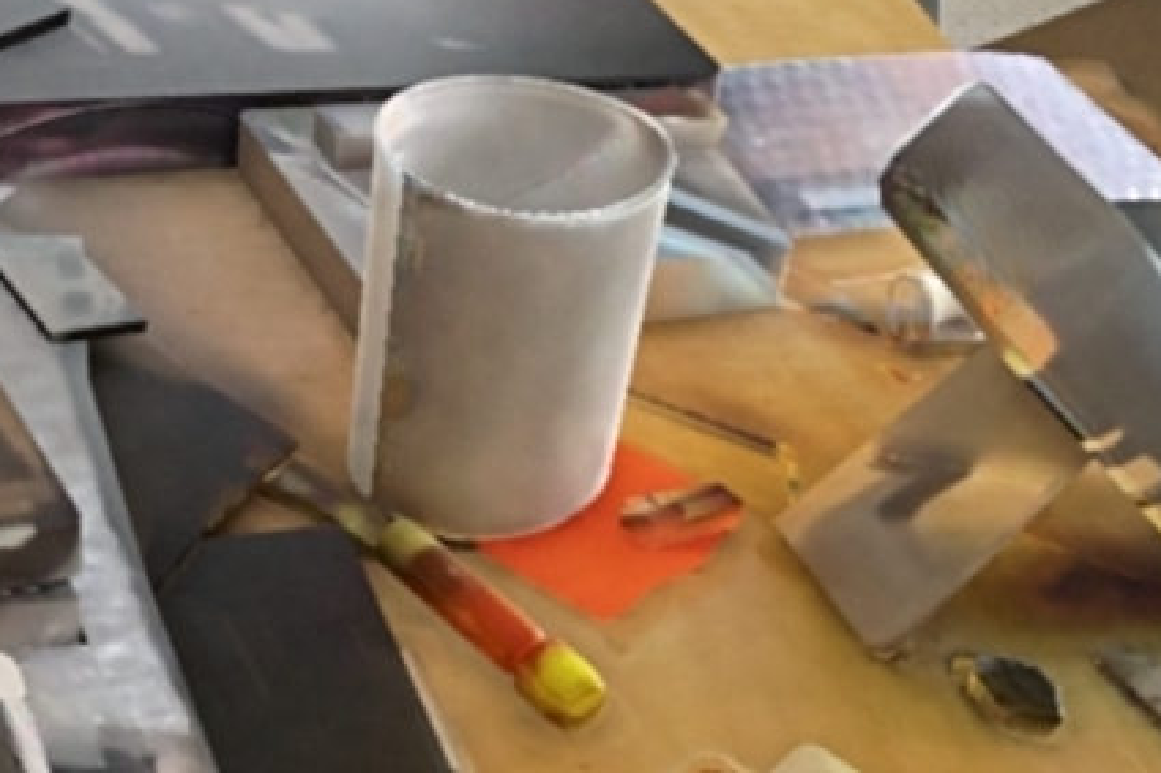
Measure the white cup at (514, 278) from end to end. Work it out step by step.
True span: about 12.5 cm
Edge pixels: (494, 537), (530, 79)
Apparent span = sqrt((530 - 494)^2 + (537 - 79)^2) = 459 px
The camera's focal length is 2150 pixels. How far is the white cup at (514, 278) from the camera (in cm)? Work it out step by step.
Depth = focal length * true span / apparent span = 2150 * 12.5 / 459 = 58.6 cm
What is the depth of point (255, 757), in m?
0.492
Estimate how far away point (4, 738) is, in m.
0.374
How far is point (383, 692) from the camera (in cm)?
51.9
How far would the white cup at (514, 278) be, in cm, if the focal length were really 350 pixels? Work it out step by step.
Depth = focal length * true span / apparent span = 350 * 12.5 / 459 = 9.5 cm
